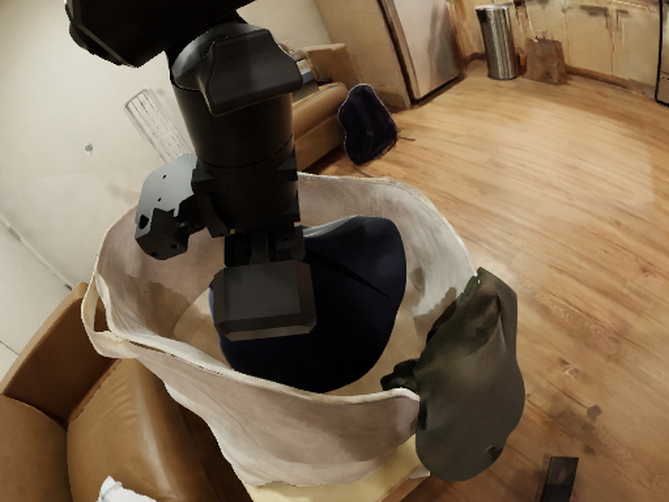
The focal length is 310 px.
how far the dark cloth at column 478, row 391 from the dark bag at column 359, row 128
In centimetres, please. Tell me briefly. Straight line: 172.6 centimetres.
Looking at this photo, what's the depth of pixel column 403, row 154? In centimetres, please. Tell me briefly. 176.3 centimetres or so.
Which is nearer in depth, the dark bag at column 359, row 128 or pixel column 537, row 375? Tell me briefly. Going with pixel column 537, row 375.
